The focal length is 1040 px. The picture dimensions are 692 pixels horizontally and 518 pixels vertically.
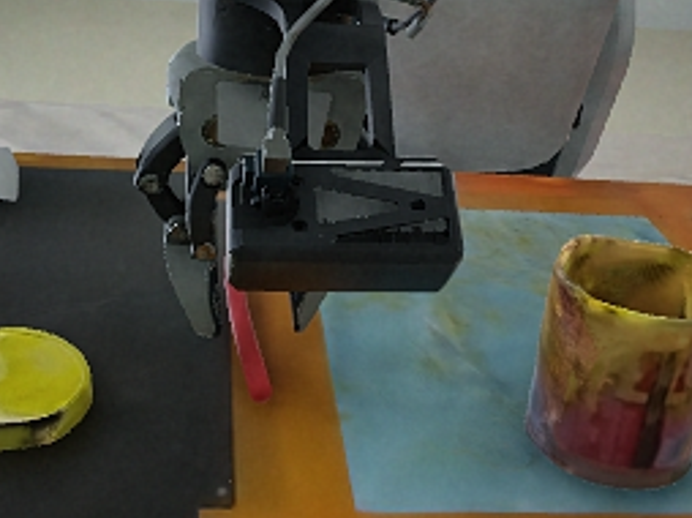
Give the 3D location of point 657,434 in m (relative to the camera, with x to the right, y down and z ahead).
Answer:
(0.111, 0.062, 0.392)

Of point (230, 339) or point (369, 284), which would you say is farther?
point (230, 339)

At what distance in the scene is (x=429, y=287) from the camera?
0.319 meters

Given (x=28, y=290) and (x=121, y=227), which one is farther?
(x=121, y=227)

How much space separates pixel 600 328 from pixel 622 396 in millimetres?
27

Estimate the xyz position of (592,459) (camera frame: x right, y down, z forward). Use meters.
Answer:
(0.090, 0.073, 0.400)

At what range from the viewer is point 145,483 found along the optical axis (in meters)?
0.374

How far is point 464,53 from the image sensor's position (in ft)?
2.241

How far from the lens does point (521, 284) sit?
1.763 feet

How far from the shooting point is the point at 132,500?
1.200 feet

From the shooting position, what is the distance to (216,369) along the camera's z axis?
0.442 m

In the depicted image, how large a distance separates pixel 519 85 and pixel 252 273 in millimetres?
442

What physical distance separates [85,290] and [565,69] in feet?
1.221

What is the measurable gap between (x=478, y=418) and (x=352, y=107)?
13.8 centimetres

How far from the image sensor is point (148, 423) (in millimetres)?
404

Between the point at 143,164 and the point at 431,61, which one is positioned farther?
the point at 431,61

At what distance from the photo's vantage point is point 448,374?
0.458 metres
